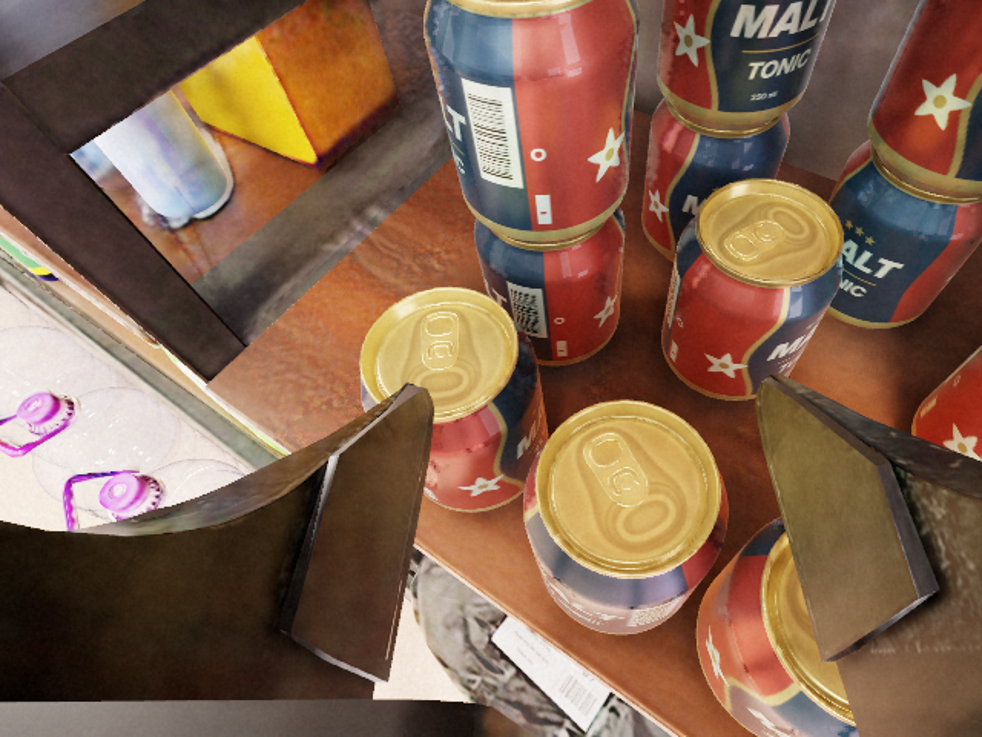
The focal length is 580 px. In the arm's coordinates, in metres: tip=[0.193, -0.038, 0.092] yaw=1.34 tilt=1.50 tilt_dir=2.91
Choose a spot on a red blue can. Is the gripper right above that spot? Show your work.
Red blue can: pixel (761, 260)
Spot straight below the gripper: (589, 442)
Offset right in the image ≈ 0.066 m
Offset up in the image ≈ 0.072 m
Image right, in the arm's axes = (cos(yaw), sin(yaw)) = (cos(1.34), sin(1.34)) = (0.229, 0.973)
Image up, in the arm's axes = (-sin(yaw), cos(yaw)) = (-0.973, 0.229)
Move = offset right × image right + offset up × image up = 0.066 × (0.229, 0.973) + 0.072 × (-0.973, 0.229) = (-0.055, 0.081) m
Goal = tip + move = (0.193, -0.038) + (-0.055, 0.081) = (0.138, 0.043) m
Distance to move = √((-0.055)² + 0.081²) = 0.098 m
Lined up (within 0.02 m)? 0.098 ≥ 0.02, so no
